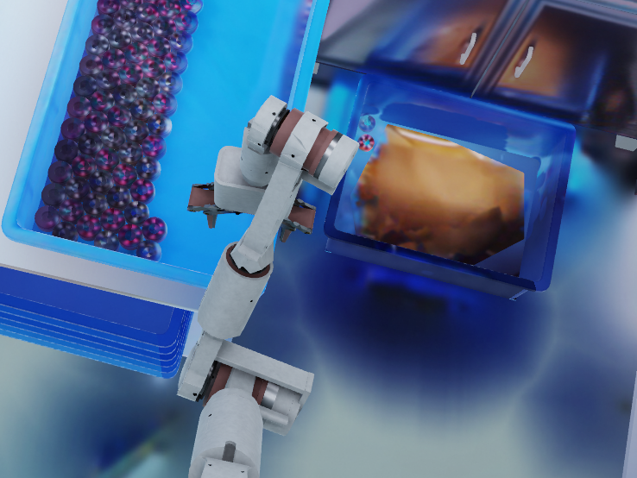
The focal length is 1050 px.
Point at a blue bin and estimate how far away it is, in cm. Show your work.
Position in the image: (418, 107)
Opposite edges: (431, 278), (475, 99)
Apparent size = √((475 − 431)² + (278 − 99)²) = 184 px
Actual size ≈ 37.3 cm
Distance from the camera = focal length × actual size / apparent size = 1050 × 37.3 / 184 = 212.9 cm
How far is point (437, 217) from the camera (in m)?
2.211
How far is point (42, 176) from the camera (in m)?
1.483
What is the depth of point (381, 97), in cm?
219.2
